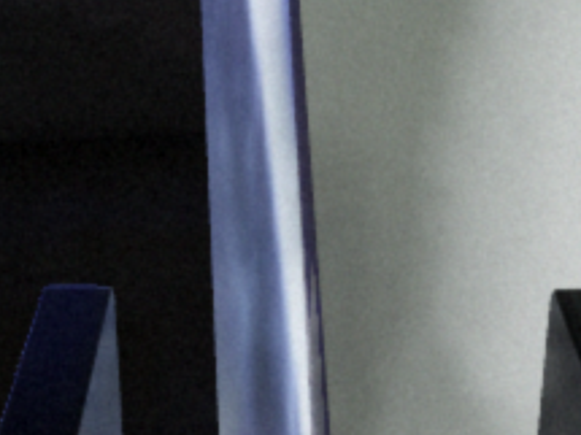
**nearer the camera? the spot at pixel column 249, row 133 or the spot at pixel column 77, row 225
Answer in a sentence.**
Pretty sure it's the spot at pixel column 249, row 133.

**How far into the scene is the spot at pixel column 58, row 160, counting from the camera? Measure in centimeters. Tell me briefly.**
Roughly 38.3cm from the viewpoint.

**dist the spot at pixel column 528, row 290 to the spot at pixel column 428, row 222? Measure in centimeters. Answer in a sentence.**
It comes to 3.2cm.

